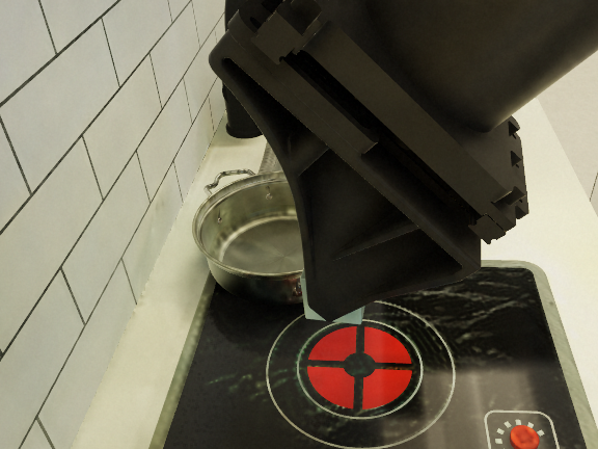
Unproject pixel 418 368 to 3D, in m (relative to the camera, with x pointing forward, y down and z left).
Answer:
(0.283, 0.070, -0.058)

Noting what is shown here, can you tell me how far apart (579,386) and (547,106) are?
188.4 centimetres

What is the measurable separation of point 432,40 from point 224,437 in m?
0.193

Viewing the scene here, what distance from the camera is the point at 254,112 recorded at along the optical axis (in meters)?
0.163

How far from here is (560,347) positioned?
28.7 centimetres

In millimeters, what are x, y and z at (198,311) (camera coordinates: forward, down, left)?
(324, 48, 55)

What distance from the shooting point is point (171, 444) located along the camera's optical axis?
26.0 cm

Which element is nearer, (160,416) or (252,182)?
(160,416)

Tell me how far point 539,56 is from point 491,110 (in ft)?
0.063

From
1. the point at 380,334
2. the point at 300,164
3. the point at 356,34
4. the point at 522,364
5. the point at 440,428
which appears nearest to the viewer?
the point at 356,34

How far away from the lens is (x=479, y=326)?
302 millimetres

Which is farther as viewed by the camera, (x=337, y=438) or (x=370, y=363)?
(x=370, y=363)

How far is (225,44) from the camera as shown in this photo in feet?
0.500

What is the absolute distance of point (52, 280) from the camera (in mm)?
249

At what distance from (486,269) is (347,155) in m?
0.203

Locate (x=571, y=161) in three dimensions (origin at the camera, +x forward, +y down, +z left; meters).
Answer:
(1.670, -0.182, -0.790)

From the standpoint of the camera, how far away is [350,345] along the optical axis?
29.7 cm

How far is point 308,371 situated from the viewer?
0.286m

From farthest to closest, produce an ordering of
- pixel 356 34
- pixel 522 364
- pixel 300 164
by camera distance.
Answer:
pixel 522 364 > pixel 300 164 > pixel 356 34

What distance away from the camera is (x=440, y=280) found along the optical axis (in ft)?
0.604

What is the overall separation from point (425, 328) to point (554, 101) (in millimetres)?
1919

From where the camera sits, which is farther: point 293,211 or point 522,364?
point 293,211

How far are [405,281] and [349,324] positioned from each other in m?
0.113
